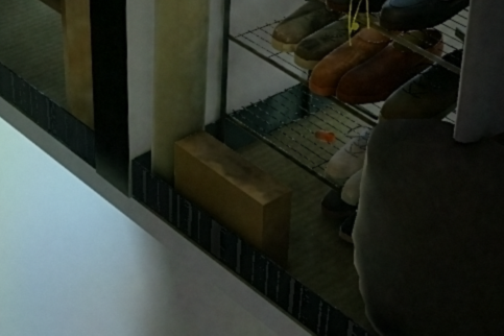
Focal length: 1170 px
The width across the brown box works out to 0.5 ft.
A ruler laid along the brown box would read about 1.0 ft.
